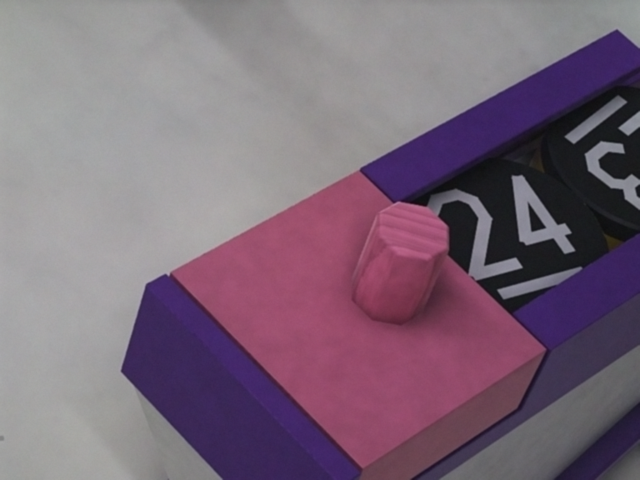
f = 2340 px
Compute the depth of the spot at pixel 500,147 in camera coordinates.
Answer: It's about 0.557 m away.
From where the camera is, is the spot at pixel 582,103 the more distant one compared to the spot at pixel 129,11? (yes/no)
Answer: no
Tell me the distance from the camera to the spot at pixel 65,62.
Answer: I'd say 0.673 m.
